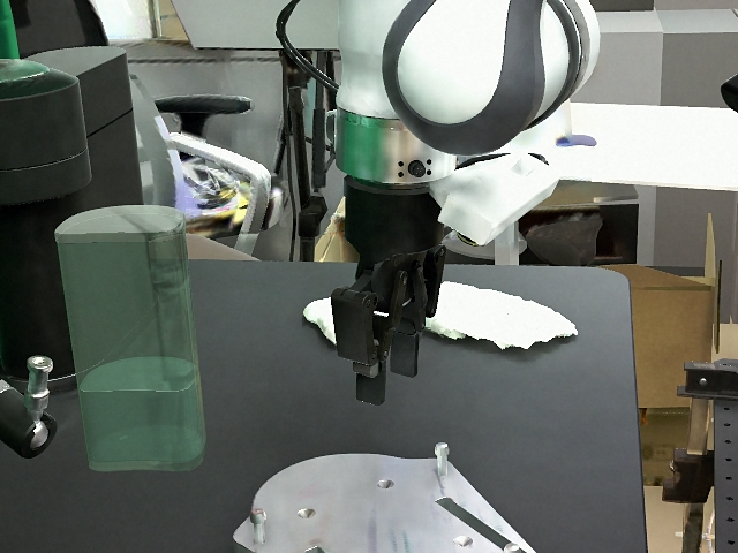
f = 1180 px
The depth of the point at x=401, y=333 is 93.1 cm.
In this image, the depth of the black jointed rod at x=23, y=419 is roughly 76.0 cm.
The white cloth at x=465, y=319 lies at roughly 122.9 cm from the camera.
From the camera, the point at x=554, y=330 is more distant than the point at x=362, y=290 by 35.2 cm.
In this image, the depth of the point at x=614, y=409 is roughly 105.9 cm.
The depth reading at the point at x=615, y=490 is 92.9 cm.
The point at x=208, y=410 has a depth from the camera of 109.4 cm.
